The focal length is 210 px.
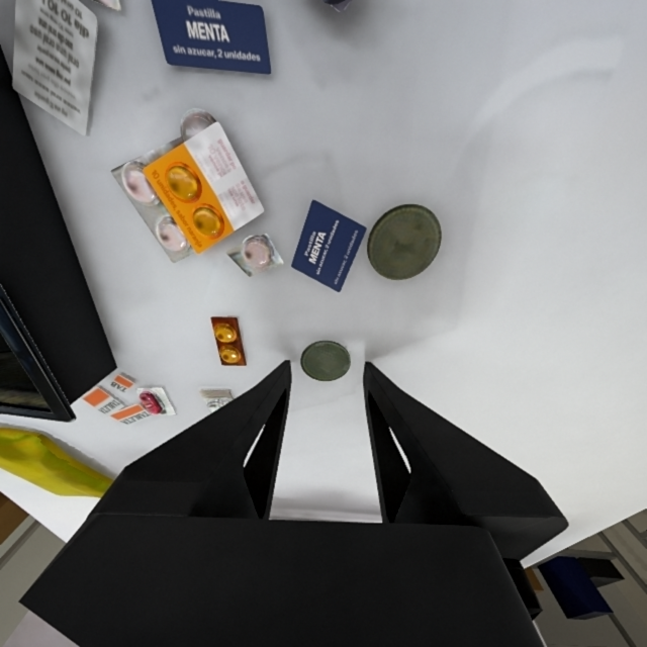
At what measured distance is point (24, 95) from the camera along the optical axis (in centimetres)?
6.9

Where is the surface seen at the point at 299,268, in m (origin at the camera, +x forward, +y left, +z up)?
(0.096, 0.011, 0.025)

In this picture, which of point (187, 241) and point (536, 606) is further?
point (187, 241)

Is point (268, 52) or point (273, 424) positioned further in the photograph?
point (273, 424)

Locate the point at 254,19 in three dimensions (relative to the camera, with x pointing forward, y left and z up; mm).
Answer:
(61, 20, 86)

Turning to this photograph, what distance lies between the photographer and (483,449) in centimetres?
4.9

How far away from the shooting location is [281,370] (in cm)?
9.7

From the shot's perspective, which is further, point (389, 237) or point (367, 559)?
point (389, 237)

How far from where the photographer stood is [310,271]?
97mm

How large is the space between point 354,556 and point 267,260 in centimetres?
9.1

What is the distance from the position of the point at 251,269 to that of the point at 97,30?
3.02 inches

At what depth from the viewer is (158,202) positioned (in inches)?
3.29

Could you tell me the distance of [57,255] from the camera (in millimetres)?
88

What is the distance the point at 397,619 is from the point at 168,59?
13.7 cm

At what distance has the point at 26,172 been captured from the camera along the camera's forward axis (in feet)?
0.247

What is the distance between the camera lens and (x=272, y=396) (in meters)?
0.081

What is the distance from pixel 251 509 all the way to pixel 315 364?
0.069m
